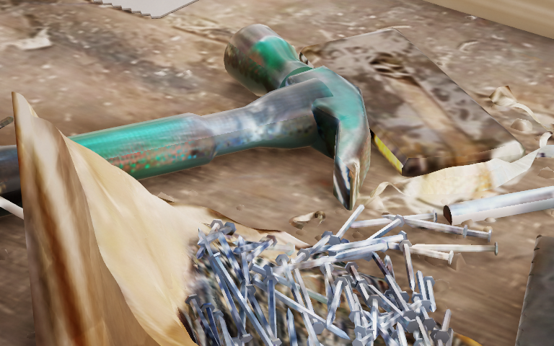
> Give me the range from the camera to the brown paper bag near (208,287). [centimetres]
It's 56.5 centimetres away.
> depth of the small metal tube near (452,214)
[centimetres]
The small metal tube near (452,214) sits about 65.2 centimetres away.
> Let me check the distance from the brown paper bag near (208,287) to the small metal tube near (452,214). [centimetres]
My estimate is 12.0 centimetres.
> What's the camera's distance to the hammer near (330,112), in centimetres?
68.8 centimetres.
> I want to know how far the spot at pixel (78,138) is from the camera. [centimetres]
The depth is 66.5 centimetres.
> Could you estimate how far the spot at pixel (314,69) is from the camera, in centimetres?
Estimated at 71.4 centimetres.
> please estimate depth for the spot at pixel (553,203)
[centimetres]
About 66.2 centimetres.
